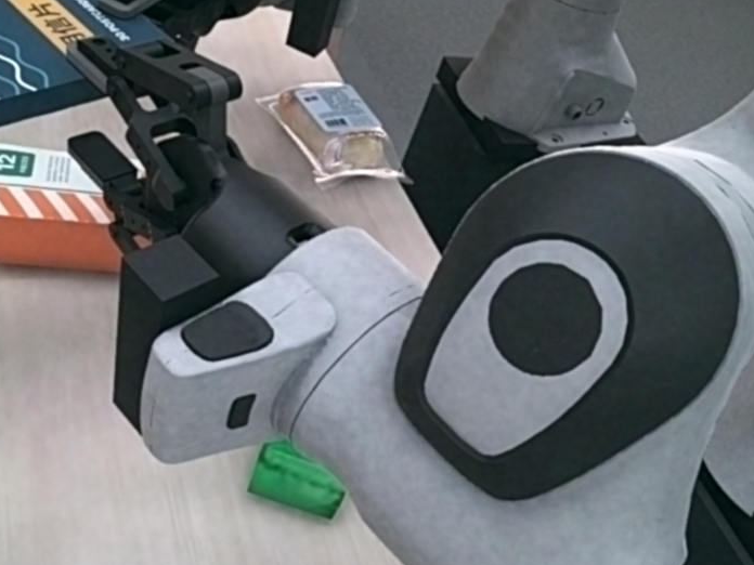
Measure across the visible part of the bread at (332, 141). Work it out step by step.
Physical span ≈ 8.0 cm
Opposite edges: (308, 159), (372, 113)
Span in pixels = sqrt((372 - 308)^2 + (159 - 113)^2) = 79 px
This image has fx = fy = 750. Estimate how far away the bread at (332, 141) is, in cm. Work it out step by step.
Distance = focal length * physical span / span in pixels = 750 * 8.0 / 79 = 75.9 cm
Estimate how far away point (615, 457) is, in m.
0.226
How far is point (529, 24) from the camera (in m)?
0.780
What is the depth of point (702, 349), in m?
0.202
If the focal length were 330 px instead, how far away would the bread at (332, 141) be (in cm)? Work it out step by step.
Distance = focal length * physical span / span in pixels = 330 * 8.0 / 79 = 33.4 cm
